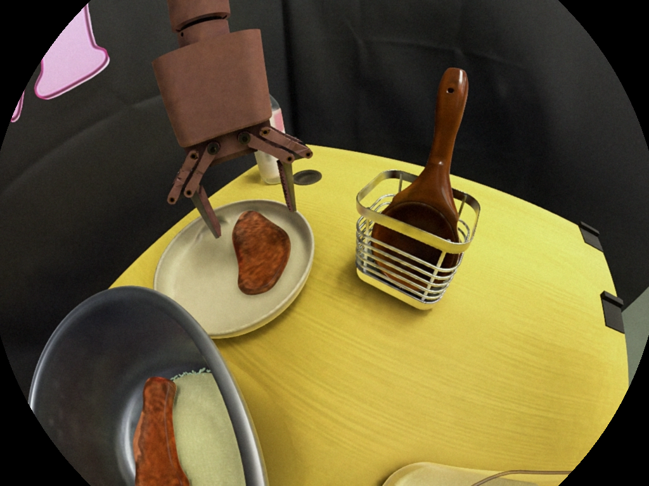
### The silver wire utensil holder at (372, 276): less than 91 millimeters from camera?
no

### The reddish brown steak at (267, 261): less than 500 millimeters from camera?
yes

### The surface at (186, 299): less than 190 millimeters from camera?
no

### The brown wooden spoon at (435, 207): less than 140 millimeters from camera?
no

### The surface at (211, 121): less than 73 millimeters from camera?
no

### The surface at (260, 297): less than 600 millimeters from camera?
yes

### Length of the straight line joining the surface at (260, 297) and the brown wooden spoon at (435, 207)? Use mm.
190

